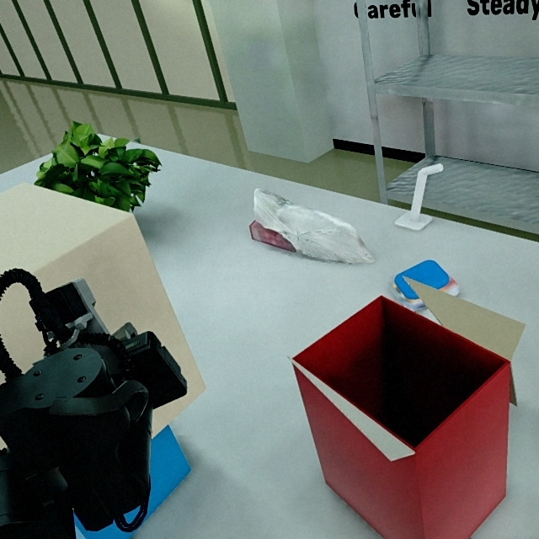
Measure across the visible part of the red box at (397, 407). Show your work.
Physical size ≈ 24.9 cm
Endpoints: (302, 398), (508, 418)
Size in the image = sqrt((508 - 302)^2 + (418 - 398)^2) = 207 px
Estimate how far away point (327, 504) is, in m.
0.769
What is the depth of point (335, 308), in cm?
113.8
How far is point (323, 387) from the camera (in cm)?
58.9
